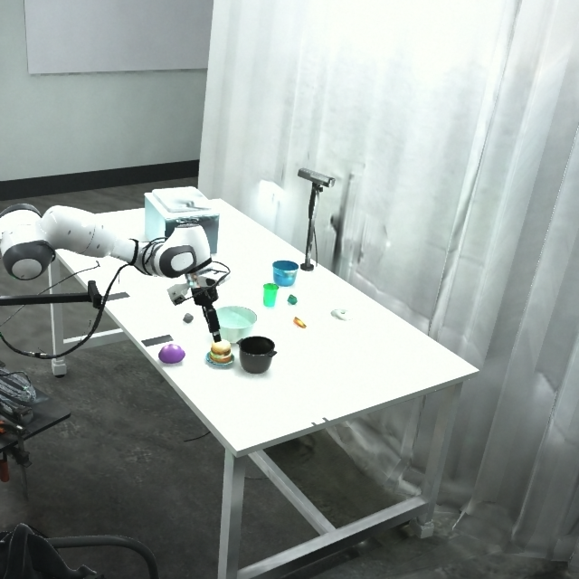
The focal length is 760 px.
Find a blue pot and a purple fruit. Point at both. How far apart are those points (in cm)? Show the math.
Blue pot: at (280, 270), depth ≈ 299.1 cm
Purple fruit: at (172, 349), depth ≈ 241.2 cm
Difference across the image ≈ 42.9 cm
Depth difference = 299.1 − 241.2 = 57.9 cm
Straight-line distance = √(difference across the image² + depth difference²) = √(42.9² + 57.9²) = 72.1 cm
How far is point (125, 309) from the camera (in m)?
2.741
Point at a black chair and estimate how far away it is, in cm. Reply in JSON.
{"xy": [151, 559], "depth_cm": 196.0}
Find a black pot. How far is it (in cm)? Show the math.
Location: (251, 359)
Edges: (238, 357), (276, 351)
Span in the image = √((276 − 238)² + (357 − 351)²) = 38 px
Actual span ≈ 12.3 cm
Distance from the camera = focal length × actual span / span in the image = 760 × 12.3 / 38 = 246.0 cm
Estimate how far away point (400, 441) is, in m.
3.189
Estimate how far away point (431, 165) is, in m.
2.829
